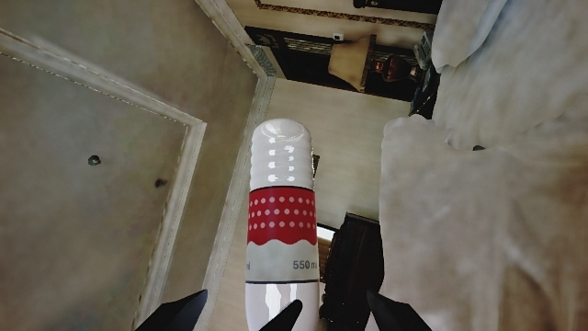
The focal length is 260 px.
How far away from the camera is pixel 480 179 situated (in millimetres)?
438

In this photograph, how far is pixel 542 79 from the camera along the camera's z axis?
1.906 ft

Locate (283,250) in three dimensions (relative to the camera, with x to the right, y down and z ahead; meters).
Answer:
(-0.008, 0.067, 0.207)

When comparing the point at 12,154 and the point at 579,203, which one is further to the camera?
the point at 12,154

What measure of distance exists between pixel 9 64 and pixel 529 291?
2.07 m

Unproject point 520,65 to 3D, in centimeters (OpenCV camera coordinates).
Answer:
(59.3, -26.1, 69.2)

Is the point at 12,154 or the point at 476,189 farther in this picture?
the point at 12,154

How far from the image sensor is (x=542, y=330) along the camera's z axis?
0.21 m

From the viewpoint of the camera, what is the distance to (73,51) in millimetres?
1441

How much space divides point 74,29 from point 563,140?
6.624 feet

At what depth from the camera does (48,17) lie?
1.30m

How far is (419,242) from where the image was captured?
0.51m

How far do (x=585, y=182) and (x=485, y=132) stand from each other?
706mm

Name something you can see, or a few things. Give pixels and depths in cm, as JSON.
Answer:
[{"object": "white bottle", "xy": [271, 266], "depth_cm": 20.3}, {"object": "pillow", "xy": [477, 21], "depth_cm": 88.6}]

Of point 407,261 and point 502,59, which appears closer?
point 407,261

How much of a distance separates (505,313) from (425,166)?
0.61 meters

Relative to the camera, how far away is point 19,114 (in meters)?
1.42

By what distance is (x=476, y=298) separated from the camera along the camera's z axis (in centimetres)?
32.9
